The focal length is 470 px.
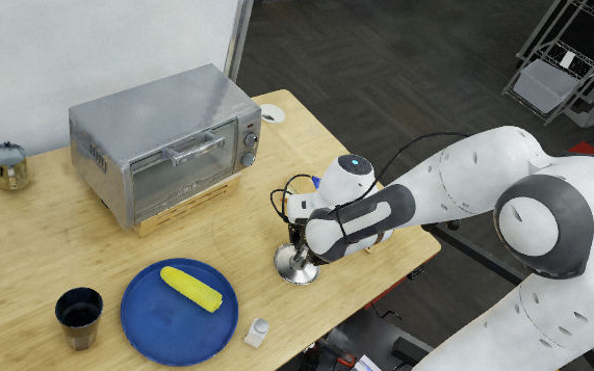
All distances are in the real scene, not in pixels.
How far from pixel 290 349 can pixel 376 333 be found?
29.9cm

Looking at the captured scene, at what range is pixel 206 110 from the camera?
1074 millimetres

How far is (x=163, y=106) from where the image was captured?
1039 millimetres

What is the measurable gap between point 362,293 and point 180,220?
486 mm

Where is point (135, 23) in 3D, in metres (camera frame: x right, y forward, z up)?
(-0.397, 1.150, 0.399)

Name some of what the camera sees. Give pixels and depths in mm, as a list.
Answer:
- yellow corn cob (203,298): 996 mm
- grey toaster oven (128,170): 915 mm
- white shaker (254,339): 979 mm
- small steel pitcher (15,167): 1024 mm
- wooden stand (218,188): 1207 mm
- dark cup (80,318): 898 mm

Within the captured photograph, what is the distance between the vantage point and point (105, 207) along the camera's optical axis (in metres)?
1.115

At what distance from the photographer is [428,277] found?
237.9cm

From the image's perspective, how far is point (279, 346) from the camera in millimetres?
1020

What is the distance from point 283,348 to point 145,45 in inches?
32.59

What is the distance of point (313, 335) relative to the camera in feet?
3.488

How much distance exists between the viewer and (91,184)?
104.4cm

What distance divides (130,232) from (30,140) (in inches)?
14.55

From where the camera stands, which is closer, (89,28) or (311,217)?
(311,217)

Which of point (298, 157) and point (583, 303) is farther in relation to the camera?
point (298, 157)

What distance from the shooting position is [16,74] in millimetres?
1031

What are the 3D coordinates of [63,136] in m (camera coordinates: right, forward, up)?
(-0.618, 1.237, 0.130)

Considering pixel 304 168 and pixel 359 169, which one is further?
pixel 304 168
